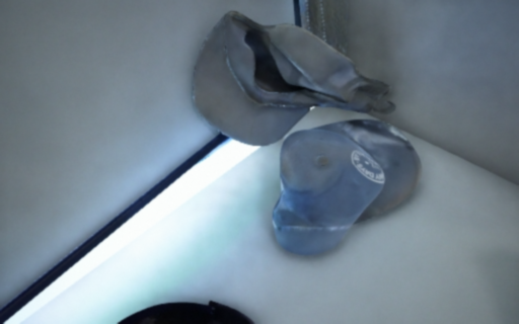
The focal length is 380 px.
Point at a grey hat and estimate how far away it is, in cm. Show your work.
Location: (277, 76)
Endpoints: (194, 67), (391, 112)
Apparent size = √((391 − 194)² + (112 − 67)²) = 202 px
Actual size ≈ 28.3 cm
Depth = focal length × actual size ÷ apparent size = 380 × 28.3 ÷ 202 = 53.2 cm
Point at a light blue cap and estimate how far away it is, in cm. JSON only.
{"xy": [327, 199], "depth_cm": 42.2}
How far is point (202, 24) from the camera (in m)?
0.460
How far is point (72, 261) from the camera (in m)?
0.444
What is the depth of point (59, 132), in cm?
37.5
